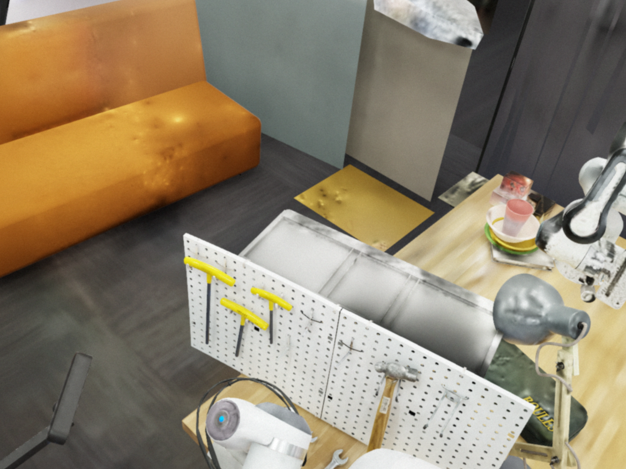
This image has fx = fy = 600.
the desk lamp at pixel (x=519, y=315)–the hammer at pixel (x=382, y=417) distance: 1.2 ft
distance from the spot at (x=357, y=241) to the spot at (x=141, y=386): 4.5 ft
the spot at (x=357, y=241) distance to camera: 4.6 ft
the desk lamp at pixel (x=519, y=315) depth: 4.0 ft
